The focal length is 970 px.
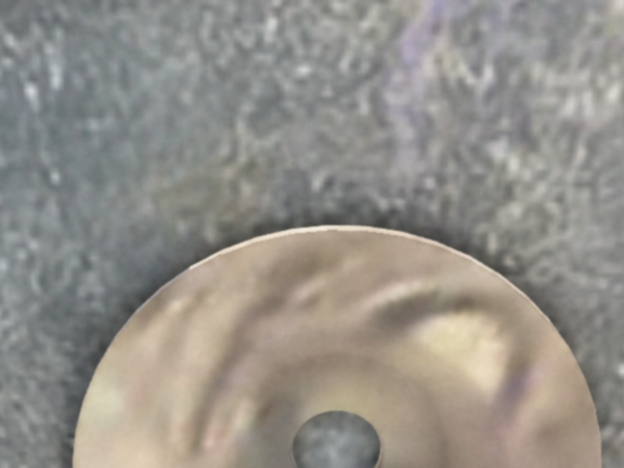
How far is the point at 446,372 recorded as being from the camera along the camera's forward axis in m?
0.181

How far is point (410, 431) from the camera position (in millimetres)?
193

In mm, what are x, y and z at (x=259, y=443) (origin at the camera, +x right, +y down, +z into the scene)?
(-10, 42, 194)

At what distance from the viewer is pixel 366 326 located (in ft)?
0.578

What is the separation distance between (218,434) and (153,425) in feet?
0.050

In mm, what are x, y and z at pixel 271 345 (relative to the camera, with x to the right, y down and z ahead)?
(-7, 20, 179)

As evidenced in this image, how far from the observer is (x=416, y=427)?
0.634ft

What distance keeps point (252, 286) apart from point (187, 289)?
11 mm

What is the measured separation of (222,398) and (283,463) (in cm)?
2.1

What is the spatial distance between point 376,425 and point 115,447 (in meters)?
0.051

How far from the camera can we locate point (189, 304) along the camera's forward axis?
0.569 ft

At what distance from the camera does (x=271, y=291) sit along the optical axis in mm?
173

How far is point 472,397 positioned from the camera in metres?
0.182

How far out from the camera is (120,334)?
0.175m

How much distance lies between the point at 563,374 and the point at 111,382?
8.3 centimetres

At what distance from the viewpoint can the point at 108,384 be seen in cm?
17.8

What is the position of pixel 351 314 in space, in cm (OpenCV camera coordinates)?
(0.7, 1.5, 17.5)

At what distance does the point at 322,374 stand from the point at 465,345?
30mm
